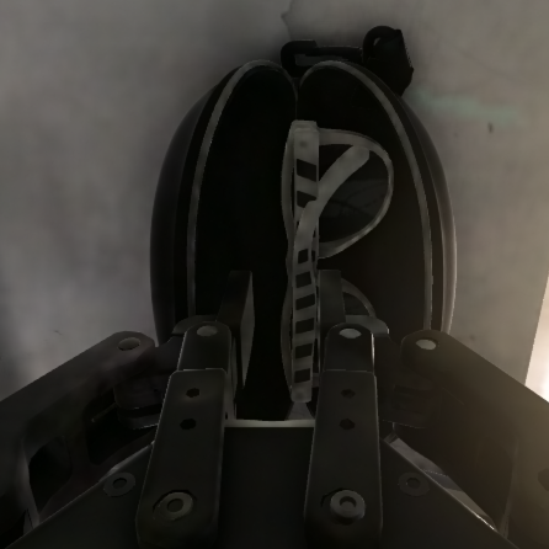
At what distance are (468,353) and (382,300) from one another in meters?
0.106

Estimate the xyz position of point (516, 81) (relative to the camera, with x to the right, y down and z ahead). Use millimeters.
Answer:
(90, -72, 184)

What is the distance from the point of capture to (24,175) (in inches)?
9.64

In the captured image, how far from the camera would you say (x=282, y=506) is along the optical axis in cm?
8.7

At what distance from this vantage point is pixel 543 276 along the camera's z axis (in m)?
0.217

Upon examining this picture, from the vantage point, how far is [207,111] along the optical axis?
0.155 m

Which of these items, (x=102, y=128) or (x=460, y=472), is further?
(x=102, y=128)

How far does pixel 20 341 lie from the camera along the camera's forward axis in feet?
0.966

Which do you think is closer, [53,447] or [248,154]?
[53,447]

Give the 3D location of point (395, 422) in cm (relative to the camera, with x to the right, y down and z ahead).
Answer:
(3.1, 3.7, 13.1)

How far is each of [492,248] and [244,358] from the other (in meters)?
0.125

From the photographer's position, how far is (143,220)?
24.3 cm

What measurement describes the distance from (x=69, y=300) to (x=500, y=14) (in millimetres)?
236

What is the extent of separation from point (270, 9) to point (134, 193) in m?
0.101

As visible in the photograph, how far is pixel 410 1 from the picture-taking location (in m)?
0.179

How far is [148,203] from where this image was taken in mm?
239

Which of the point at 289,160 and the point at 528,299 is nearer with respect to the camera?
the point at 289,160

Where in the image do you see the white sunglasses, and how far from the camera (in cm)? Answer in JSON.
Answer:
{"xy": [358, 175], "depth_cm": 19.4}
